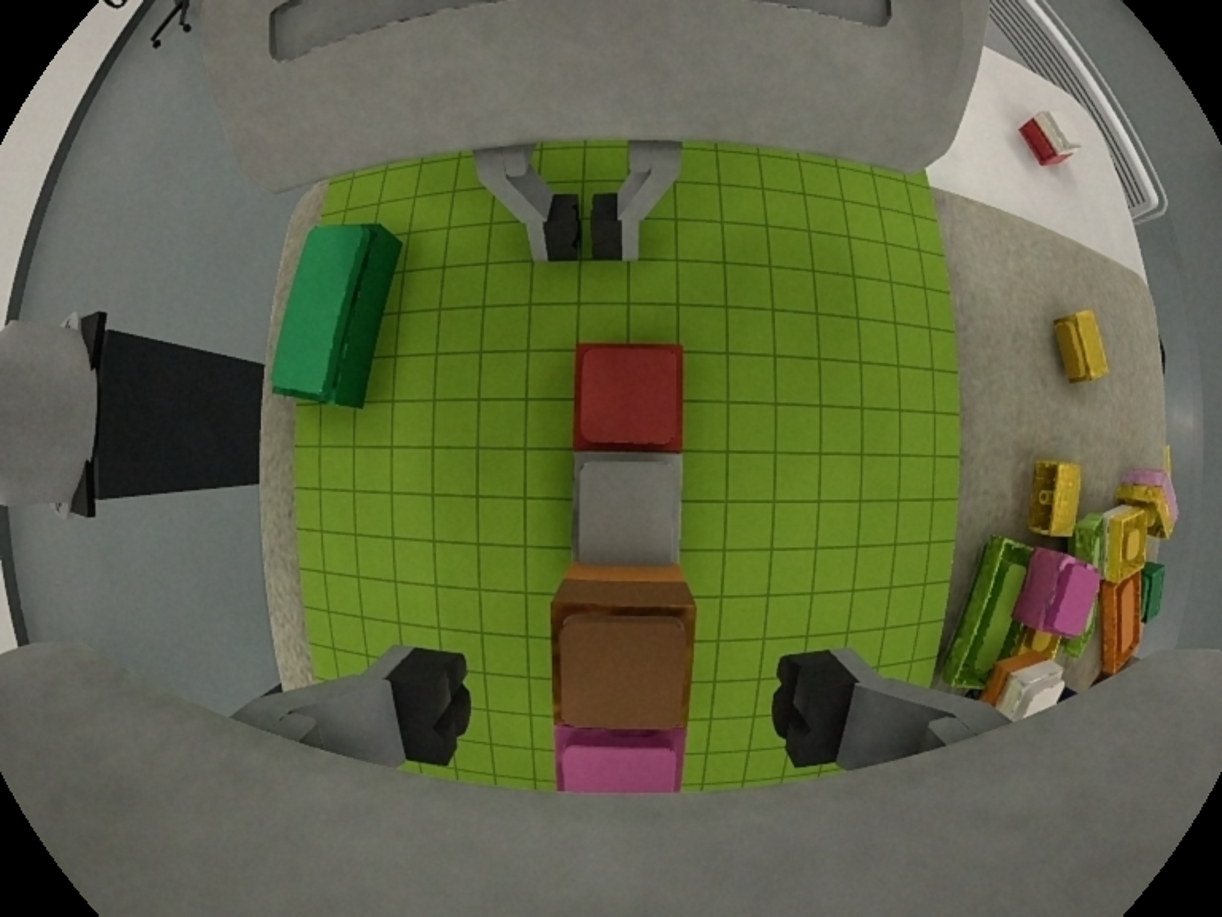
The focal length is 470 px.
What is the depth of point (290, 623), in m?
0.17
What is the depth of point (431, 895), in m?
0.02
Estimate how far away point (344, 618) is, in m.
0.15
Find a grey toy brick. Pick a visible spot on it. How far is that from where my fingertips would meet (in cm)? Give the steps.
Where the fingertips would meet: at (622, 688), depth ≈ 8.7 cm
Grey toy brick: at (635, 516), depth ≈ 13.1 cm
Ahead = object depth - fingertip depth = 13.1 - 8.7 = 4.4 cm
Right of the fingertips ≈ 0.5 cm
Down from the fingertips ≈ -3.0 cm
Total distance = sqrt(ahead^2 + right^2 + down^2) = sqrt(4.4^2 + 0.5^2 + (-3.0)^2) = 5.3 cm
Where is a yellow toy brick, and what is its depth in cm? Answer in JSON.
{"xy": [1065, 487], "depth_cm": 13.6}
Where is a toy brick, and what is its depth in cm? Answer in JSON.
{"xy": [1140, 479], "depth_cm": 13.5}
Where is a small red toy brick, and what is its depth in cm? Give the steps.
Position in the image: (613, 378)
Edges: (574, 397), (682, 397)
Size in the image = 682 - 574 = 108 px
True size ≈ 3.1 cm
Distance = focal length * true size / size in the image = 470 * 3.1 / 108 = 13.5 cm
